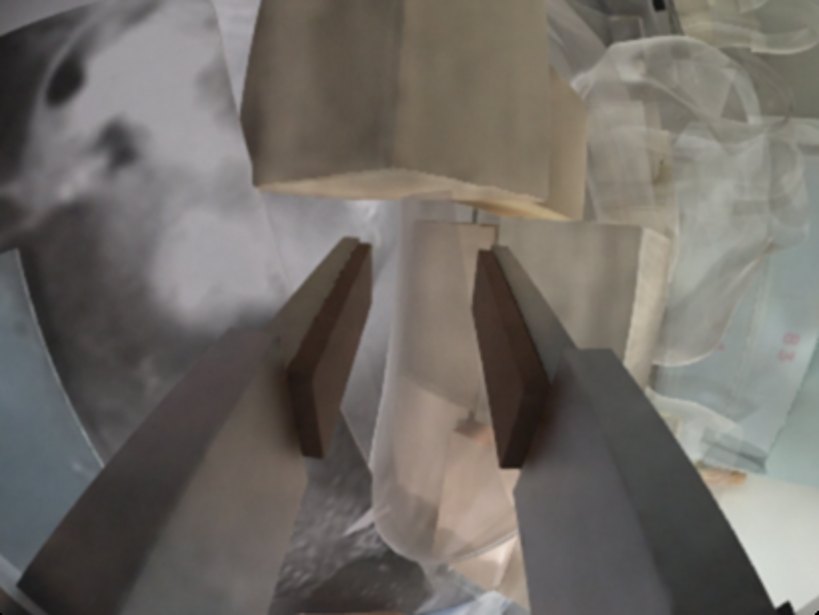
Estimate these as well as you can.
[request] Tell me how far the end effector's fingertips are from the spot at pixel (255, 47).
[reply] Around 9.2cm, I'd say.
[request] Where do I need to move, side to side and up and down, to be pointing at the spot at pixel (251, 305)?
[reply] Shift 4.8cm to the left and 1.4cm down.
[request] What's the approach-axis offset to the spot at pixel (251, 305) from the fingertips?
[reply] Around 0.8cm forward.
[request] What's the distance from the claw tips to the spot at pixel (555, 113)?
[reply] 11.9cm from the fingertips.
